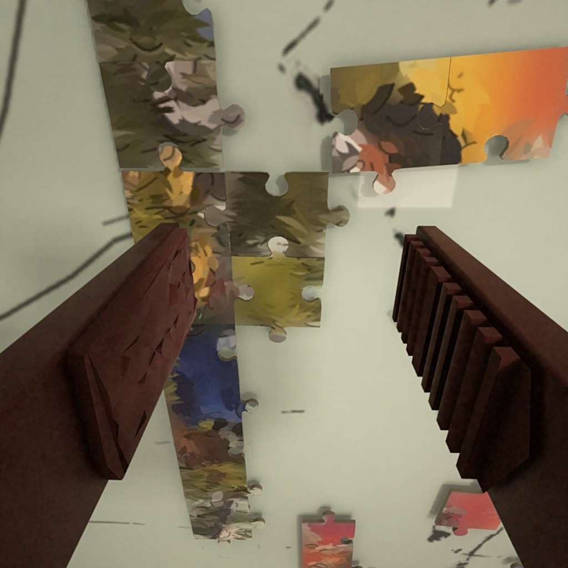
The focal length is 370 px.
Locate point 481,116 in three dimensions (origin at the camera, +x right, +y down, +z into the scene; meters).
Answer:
(0.055, -0.047, 0.104)

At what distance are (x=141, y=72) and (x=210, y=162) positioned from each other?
2.9 cm

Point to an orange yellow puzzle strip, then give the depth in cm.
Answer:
(394, 113), 10.4 cm

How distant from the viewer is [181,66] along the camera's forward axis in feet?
0.329

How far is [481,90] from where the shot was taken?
101mm

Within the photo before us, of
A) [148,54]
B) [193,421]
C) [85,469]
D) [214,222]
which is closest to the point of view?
[85,469]

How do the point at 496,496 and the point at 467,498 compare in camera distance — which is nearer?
the point at 496,496

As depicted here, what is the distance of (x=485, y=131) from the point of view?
106mm

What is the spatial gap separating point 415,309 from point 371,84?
2.64 inches

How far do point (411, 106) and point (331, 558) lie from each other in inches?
8.94

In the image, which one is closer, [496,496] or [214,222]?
[496,496]

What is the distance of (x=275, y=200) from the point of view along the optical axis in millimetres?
116

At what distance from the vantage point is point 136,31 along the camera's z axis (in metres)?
0.097

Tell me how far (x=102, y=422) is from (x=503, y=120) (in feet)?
0.393

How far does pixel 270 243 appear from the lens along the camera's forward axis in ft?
0.403

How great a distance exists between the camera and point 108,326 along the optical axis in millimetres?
45

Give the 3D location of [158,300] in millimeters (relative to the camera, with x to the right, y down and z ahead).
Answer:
(-21, 3, 61)

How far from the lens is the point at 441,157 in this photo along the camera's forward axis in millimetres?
110

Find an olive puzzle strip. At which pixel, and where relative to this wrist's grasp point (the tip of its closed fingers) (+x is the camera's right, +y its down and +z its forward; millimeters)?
(122, 25), offset (-44, -65, 14)
